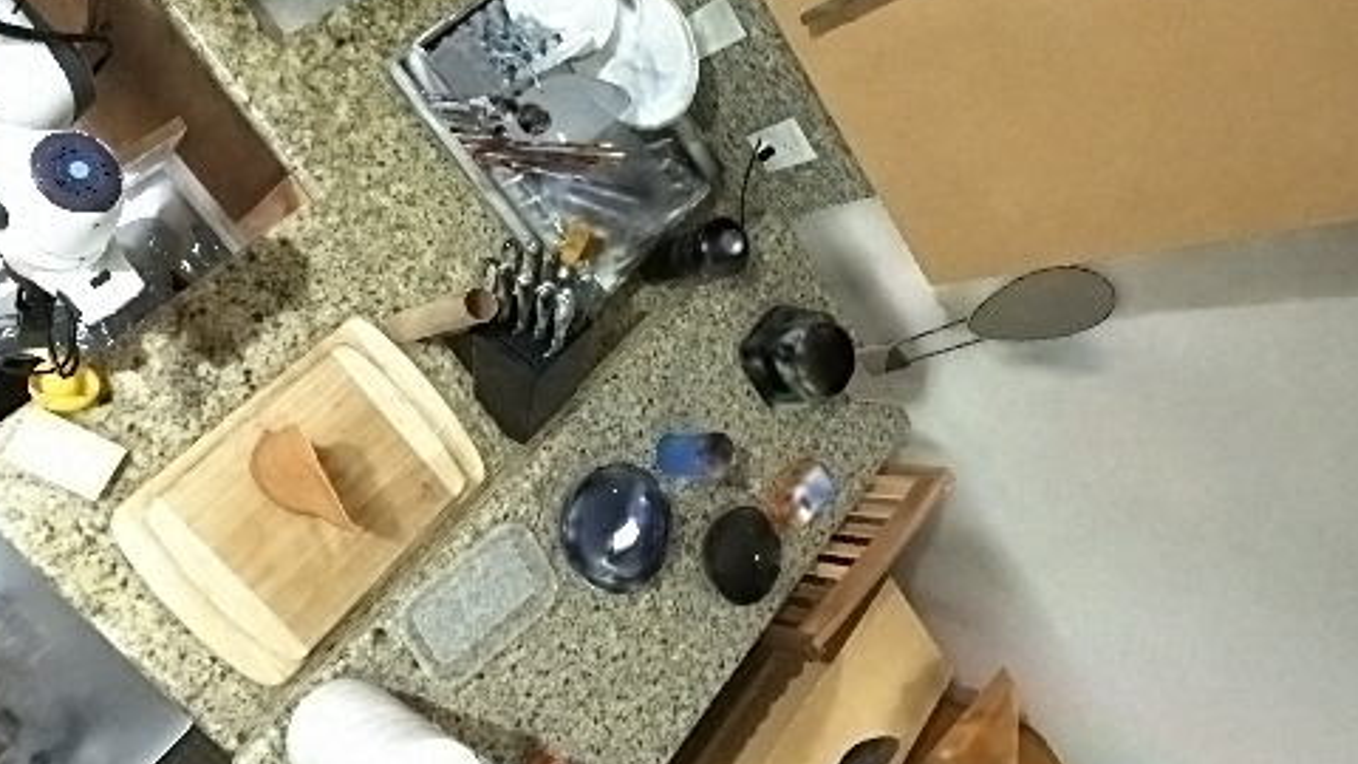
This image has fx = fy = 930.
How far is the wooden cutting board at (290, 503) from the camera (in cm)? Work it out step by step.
Real span ~ 45.0 cm
Edges: (175, 619), (421, 373)
Span in the image = sqrt((421 - 175)**2 + (619 - 373)**2) = 348 px
Depth = focal length * real span / span in the image = 930 * 45.0 / 348 = 120.3 cm
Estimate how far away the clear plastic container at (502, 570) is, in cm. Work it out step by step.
Real span ~ 22.1 cm
Edges: (414, 656), (543, 553)
Span in the image = sqrt((543 - 414)**2 + (656 - 553)**2) = 165 px
Depth = focal length * real span / span in the image = 930 * 22.1 / 165 = 124.6 cm
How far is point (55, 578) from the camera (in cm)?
111.3
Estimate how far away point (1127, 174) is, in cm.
85.0
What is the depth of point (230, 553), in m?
1.19
